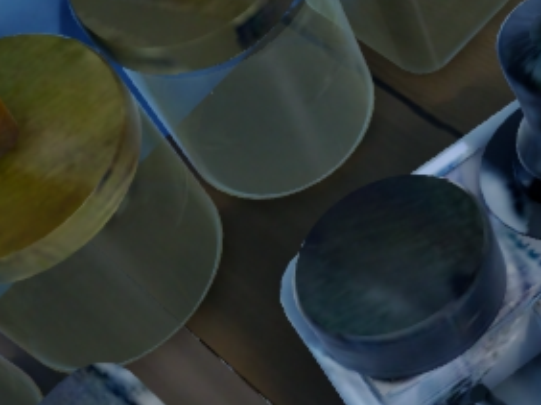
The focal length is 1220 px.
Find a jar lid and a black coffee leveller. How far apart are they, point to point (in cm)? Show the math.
Jar lid: pixel (39, 137), depth ≈ 40.4 cm
Black coffee leveller: pixel (373, 298), depth ≈ 37.4 cm
Difference across the image ≈ 12.2 cm
Depth difference = 40.4 - 37.4 = 3.0 cm
Total distance = √(difference across the image² + depth difference²) = √(12.2² + 3.0²) = 12.6 cm
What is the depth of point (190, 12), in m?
0.42
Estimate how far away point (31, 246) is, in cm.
38.3
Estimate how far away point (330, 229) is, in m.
0.39
